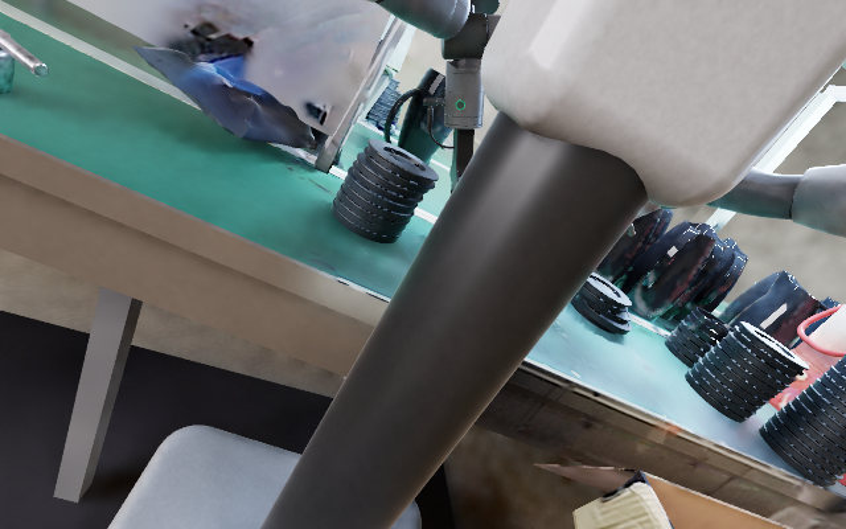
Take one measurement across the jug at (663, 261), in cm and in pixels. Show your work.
True size ≈ 11.8 cm
Endpoints: (649, 247), (688, 286)
Size in the image = √((688 − 649)² + (286 − 247)²) = 55 px
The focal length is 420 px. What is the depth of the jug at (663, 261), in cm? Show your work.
Distance from the camera = focal length × true size / size in the image = 420 × 11.8 / 55 = 90.1 cm
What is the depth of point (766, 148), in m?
0.257
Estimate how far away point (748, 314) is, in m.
1.035
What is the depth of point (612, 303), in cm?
75.1
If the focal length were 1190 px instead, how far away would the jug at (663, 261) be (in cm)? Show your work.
Distance from the camera = focal length × true size / size in the image = 1190 × 11.8 / 55 = 255.3 cm
